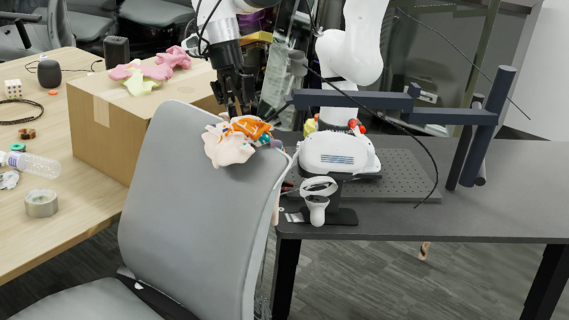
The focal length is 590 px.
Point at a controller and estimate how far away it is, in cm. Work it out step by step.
Location: (316, 201)
Edges: (299, 192), (328, 204)
Apparent span = √((328 − 299)² + (204 − 192)²) = 31 px
True span ≈ 8.1 cm
Distance = focal length × true span ÷ apparent span = 590 × 8.1 ÷ 31 = 154.2 cm
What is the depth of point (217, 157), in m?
1.296
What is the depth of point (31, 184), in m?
1.758
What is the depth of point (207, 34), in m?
1.281
